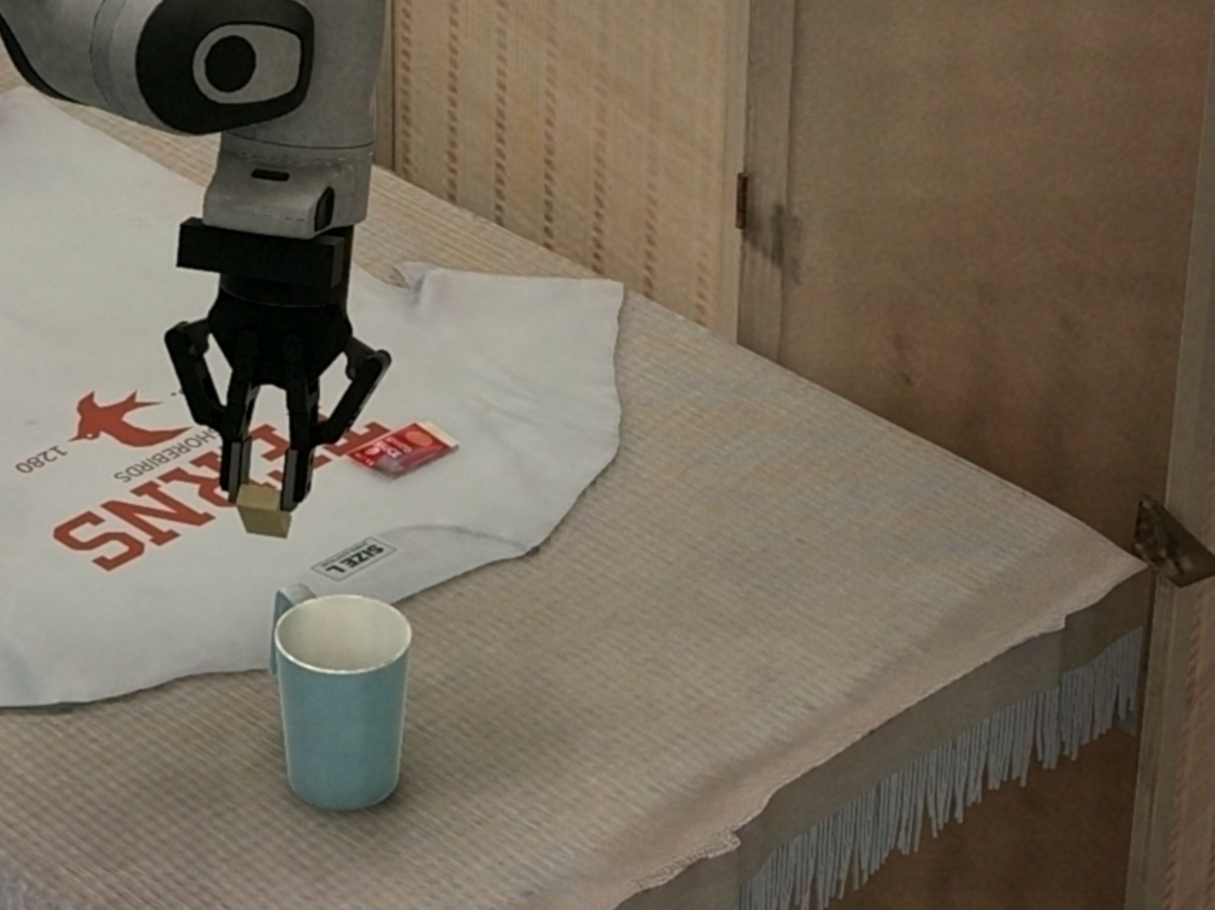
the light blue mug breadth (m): 0.07
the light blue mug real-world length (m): 0.12
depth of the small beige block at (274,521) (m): 2.96
